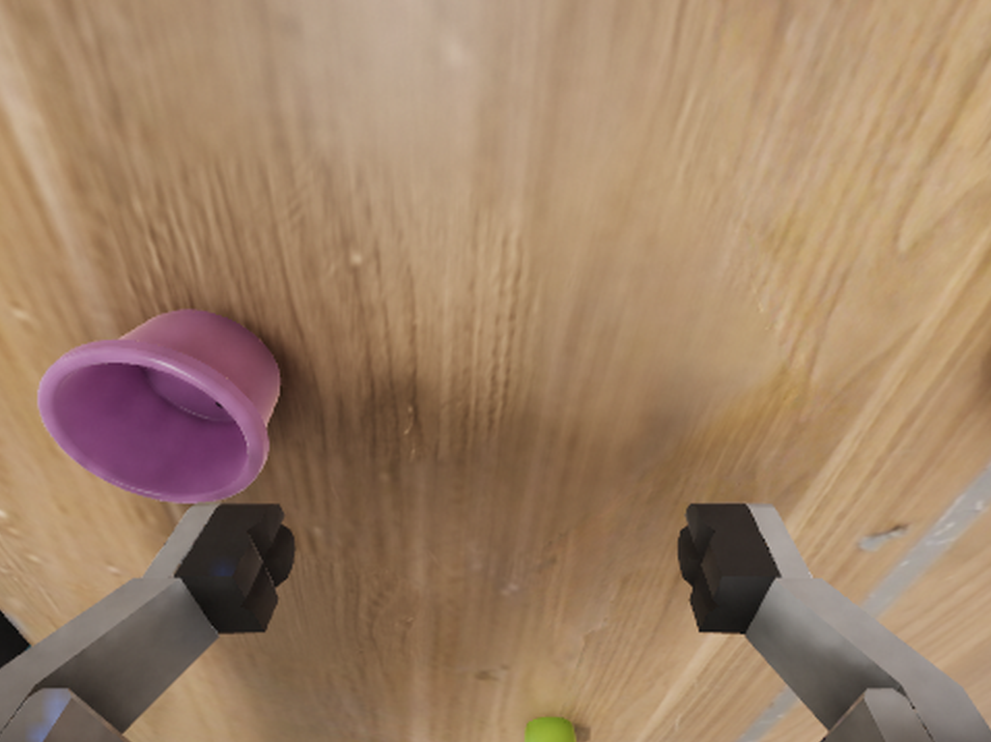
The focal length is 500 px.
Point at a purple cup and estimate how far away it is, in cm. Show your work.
Pixel: (150, 394)
Endpoints: (139, 495), (173, 311)
Size in pixels = sqrt((173 - 139)**2 + (495 - 311)**2) = 187 px
Actual size ~ 5.9 cm
Distance = focal length * actual size / size in pixels = 500 * 5.9 / 187 = 15.8 cm
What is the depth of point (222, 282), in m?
0.16
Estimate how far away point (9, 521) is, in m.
0.22
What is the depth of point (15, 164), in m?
0.13
